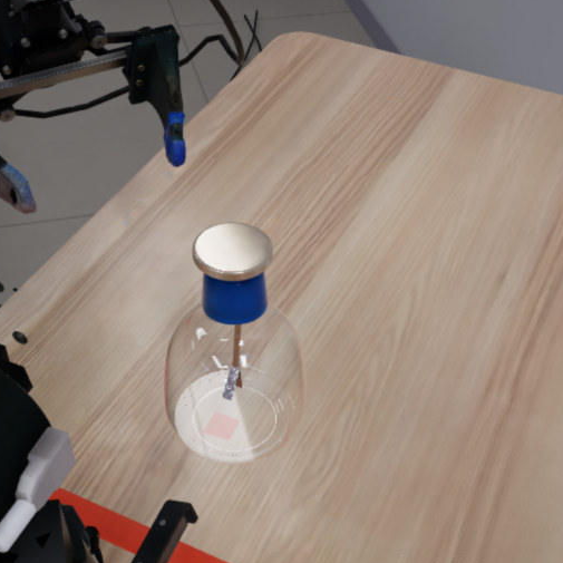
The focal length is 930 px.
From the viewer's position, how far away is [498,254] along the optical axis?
2.593 ft

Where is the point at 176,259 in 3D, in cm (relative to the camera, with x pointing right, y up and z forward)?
(-8.7, 1.9, 77.0)

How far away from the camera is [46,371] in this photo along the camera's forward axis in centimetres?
67.3

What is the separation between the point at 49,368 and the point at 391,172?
0.38m

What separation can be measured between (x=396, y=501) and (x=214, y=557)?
124 mm

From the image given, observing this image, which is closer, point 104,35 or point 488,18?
point 104,35

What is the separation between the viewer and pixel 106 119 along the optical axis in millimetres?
2231

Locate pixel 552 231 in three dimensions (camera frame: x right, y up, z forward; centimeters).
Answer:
(23.8, 4.4, 81.7)

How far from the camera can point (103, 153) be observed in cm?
212.7

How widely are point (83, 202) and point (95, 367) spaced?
136.3cm

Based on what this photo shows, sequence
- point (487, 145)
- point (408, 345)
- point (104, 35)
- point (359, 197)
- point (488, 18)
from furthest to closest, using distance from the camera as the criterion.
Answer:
1. point (488, 18)
2. point (487, 145)
3. point (359, 197)
4. point (408, 345)
5. point (104, 35)

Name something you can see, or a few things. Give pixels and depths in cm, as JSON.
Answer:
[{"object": "clear glass container", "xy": [226, 414], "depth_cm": 57.3}, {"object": "blue stopper", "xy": [232, 244], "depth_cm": 54.2}]

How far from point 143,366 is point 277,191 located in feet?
0.79

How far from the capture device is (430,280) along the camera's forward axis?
2.502 feet

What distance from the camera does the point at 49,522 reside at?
0.939ft

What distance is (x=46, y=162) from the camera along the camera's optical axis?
6.868 feet

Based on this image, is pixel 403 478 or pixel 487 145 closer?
pixel 403 478

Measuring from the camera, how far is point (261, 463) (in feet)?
2.04
